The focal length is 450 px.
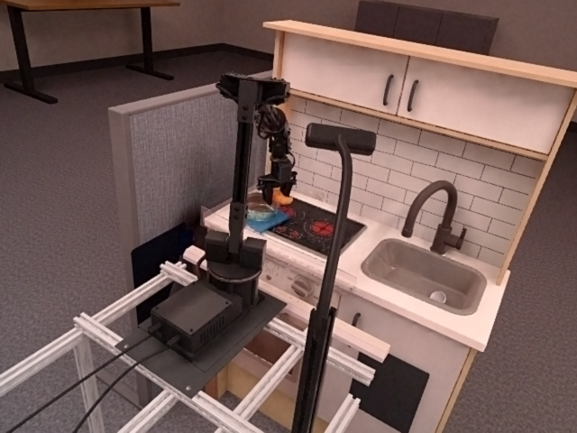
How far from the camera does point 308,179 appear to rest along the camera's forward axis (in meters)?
1.204

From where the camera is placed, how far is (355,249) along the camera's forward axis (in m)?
1.019

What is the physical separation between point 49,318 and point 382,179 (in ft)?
4.228

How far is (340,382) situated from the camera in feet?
3.420

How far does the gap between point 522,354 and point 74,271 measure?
179.4 centimetres

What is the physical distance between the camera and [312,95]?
1.030 metres

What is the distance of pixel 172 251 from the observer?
1132 mm

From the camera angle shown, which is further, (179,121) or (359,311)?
(179,121)

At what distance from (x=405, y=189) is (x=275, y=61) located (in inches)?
16.87

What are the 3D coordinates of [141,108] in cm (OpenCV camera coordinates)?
(-29.6, -21.6, 89.5)

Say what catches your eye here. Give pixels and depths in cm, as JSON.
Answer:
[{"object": "tap spout", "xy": [409, 225], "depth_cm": 93.1}, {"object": "blue folded cloth", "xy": [260, 229], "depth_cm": 103.4}, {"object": "oven knob", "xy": [302, 289], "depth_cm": 97.0}]

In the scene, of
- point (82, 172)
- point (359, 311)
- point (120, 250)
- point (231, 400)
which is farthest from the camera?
point (82, 172)

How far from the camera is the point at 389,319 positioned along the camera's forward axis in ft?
2.941

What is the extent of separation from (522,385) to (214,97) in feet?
4.603

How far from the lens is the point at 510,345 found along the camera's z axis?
1717 millimetres

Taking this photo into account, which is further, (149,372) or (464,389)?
(464,389)

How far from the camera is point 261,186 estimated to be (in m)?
0.998

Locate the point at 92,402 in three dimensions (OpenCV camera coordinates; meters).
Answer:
(-0.366, 0.347, 0.832)
